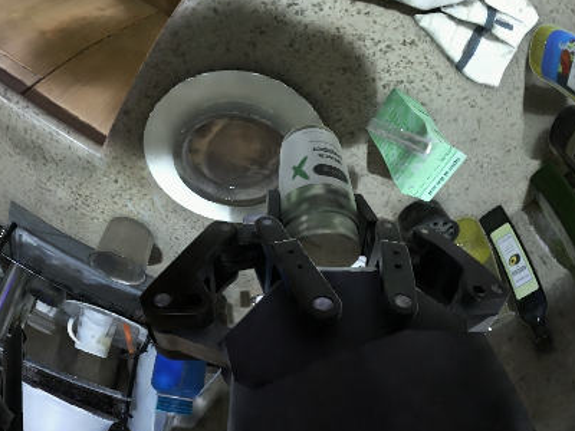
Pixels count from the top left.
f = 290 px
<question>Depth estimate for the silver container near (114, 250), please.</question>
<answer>373 millimeters</answer>
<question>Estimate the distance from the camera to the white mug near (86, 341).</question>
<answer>489 millimeters</answer>
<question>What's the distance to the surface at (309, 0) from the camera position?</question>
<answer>209 millimeters</answer>
